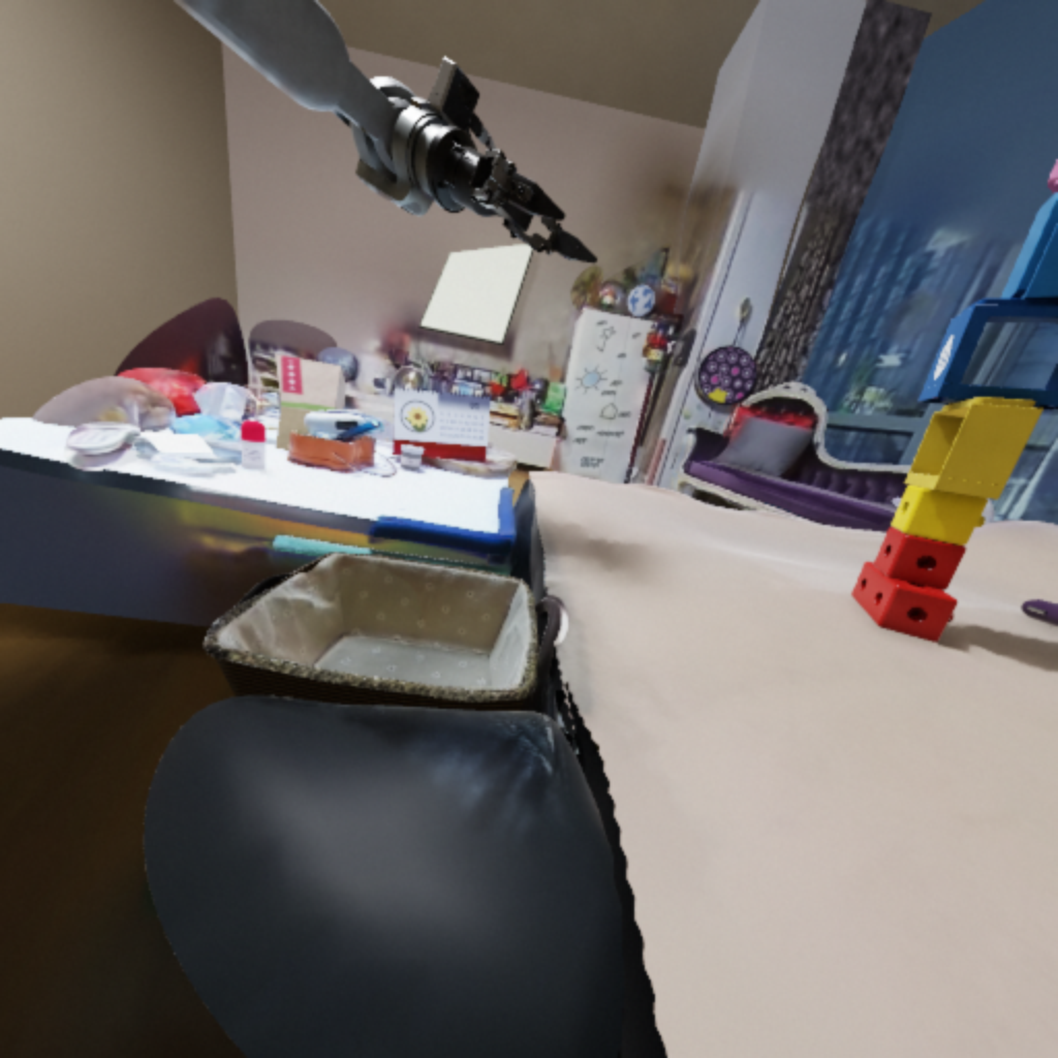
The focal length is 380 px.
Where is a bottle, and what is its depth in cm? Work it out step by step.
Position in the image: (255, 432)
Edge pixels: (253, 419), (253, 470)
Span in the image = 470 − 419 = 51 px
Physical span ≈ 8.7 cm
Depth = focal length × physical span / span in the image = 380 × 8.7 / 51 = 64.8 cm
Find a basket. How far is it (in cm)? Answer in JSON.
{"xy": [271, 643], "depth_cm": 31.5}
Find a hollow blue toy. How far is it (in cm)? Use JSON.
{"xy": [953, 344], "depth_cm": 26.1}
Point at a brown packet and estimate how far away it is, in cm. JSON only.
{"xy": [114, 395], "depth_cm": 69.1}
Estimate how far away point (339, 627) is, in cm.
40.6
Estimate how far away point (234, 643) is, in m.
0.277
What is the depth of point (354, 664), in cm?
37.3
